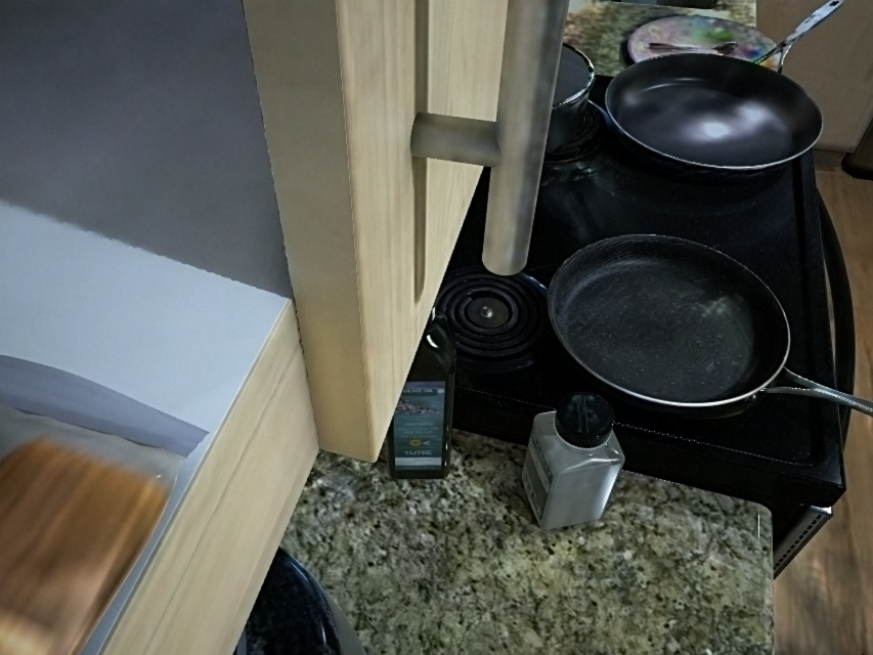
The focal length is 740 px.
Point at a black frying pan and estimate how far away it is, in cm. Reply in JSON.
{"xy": [724, 318], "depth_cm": 92.5}
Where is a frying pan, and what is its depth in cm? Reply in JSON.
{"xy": [731, 125], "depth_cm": 118.7}
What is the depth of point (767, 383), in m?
0.810
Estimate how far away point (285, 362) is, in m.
0.181
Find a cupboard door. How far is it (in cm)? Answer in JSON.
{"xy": [440, 99], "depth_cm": 20.2}
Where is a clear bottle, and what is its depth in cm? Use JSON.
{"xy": [566, 471], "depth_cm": 73.0}
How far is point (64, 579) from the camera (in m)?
0.113
